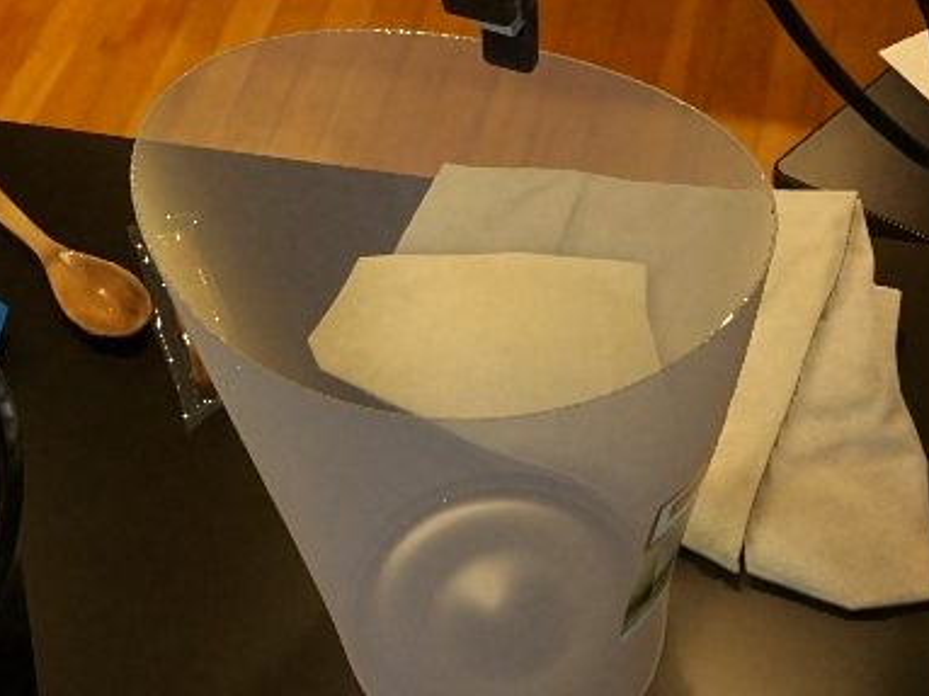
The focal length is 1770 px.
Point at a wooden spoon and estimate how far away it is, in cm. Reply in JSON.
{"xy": [93, 299], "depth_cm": 109.3}
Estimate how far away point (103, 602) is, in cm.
94.8
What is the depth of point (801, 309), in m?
0.971
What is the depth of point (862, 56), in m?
2.155
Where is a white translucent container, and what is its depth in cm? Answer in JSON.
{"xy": [440, 219], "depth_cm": 82.5}
